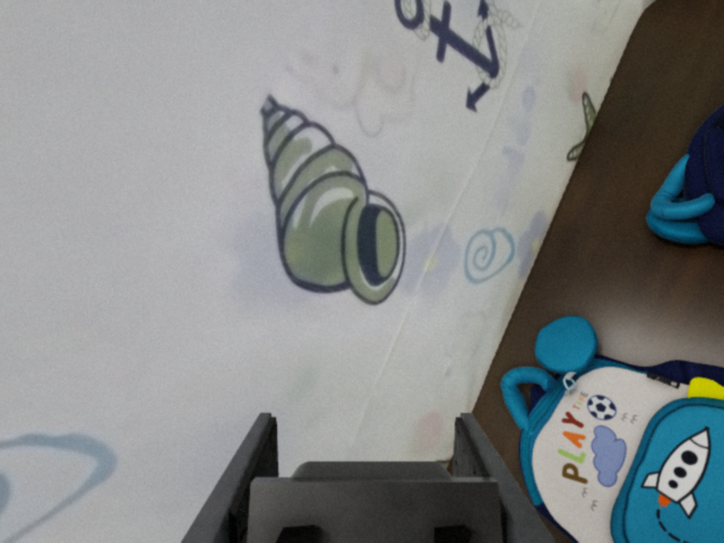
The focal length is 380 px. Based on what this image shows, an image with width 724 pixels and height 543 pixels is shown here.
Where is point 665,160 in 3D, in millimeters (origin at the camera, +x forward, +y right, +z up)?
(593, 474, 174)

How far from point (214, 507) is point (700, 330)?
62.3cm

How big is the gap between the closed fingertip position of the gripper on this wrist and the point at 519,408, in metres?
0.510

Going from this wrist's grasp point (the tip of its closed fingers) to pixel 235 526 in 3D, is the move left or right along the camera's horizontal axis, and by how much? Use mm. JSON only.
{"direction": "left", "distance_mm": 32}

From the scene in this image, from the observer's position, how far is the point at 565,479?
0.488 meters

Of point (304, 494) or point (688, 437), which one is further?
point (688, 437)

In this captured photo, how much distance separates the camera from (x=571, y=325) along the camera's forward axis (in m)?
0.569

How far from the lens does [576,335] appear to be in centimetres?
55.5

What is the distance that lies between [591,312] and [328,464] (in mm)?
636

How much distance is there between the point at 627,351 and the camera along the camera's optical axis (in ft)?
1.758

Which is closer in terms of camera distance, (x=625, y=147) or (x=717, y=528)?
(x=717, y=528)

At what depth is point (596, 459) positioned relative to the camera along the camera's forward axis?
0.476 m

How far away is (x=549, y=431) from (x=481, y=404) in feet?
0.411

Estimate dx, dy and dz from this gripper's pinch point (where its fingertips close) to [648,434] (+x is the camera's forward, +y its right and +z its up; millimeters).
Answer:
(305, 333, -127)

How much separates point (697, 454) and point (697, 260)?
10.24 inches

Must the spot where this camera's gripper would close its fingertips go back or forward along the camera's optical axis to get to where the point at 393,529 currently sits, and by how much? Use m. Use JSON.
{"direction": "back", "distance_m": 0.097}

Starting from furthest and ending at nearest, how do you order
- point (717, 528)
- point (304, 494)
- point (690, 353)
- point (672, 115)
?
point (672, 115) → point (690, 353) → point (717, 528) → point (304, 494)

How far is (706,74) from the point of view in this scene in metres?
0.601

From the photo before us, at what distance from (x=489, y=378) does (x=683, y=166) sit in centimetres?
42.5

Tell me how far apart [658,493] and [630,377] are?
0.434 feet

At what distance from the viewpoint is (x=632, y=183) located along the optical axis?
2.005 ft

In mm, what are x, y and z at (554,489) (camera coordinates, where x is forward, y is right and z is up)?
(487, 247, -279)

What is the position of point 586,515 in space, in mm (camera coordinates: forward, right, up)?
(451, 266, -289)

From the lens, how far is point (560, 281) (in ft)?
2.059

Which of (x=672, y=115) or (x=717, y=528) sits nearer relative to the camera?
(x=717, y=528)

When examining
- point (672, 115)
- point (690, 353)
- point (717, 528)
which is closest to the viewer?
point (717, 528)

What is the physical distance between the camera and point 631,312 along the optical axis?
0.549 metres
